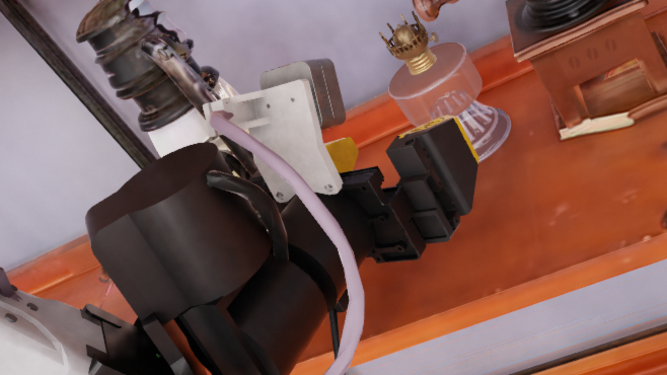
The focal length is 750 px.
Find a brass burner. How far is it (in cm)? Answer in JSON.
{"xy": [421, 53], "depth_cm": 56.3}
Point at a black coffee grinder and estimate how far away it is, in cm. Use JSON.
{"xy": [583, 54], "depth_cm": 50.0}
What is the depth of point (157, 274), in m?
0.351
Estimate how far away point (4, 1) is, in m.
0.677
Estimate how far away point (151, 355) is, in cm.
38.0
